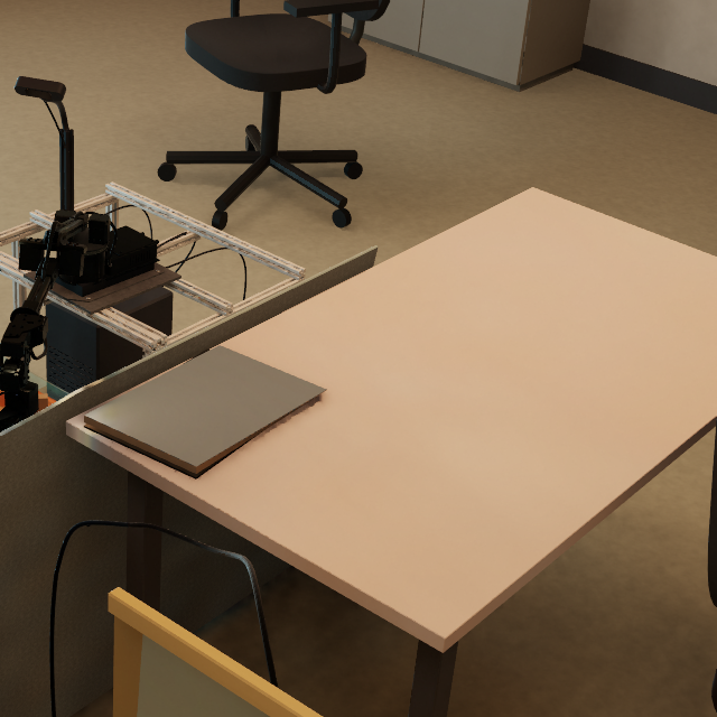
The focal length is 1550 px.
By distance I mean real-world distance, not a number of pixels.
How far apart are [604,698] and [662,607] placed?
12.81 inches

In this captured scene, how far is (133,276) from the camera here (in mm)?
2917

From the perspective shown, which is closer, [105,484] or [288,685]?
[105,484]

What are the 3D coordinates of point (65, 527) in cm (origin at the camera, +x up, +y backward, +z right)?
(-27.3, -250.3, -47.4)

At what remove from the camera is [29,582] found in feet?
8.194

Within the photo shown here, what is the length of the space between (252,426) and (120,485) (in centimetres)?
36.6

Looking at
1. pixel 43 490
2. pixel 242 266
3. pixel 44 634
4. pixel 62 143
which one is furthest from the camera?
pixel 242 266

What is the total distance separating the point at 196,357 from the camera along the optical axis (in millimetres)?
2473

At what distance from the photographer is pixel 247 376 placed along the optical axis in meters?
2.436

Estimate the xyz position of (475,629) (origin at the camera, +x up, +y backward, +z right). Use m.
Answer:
(-0.536, -3.067, 0.232)

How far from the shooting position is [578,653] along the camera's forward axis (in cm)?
303.0

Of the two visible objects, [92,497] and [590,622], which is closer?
[92,497]

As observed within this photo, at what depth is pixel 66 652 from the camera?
2679 mm

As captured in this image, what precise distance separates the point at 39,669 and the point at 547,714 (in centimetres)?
93.4

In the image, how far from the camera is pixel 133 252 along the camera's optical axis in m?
2.890

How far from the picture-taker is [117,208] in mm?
3265

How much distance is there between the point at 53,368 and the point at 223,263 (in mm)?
1154

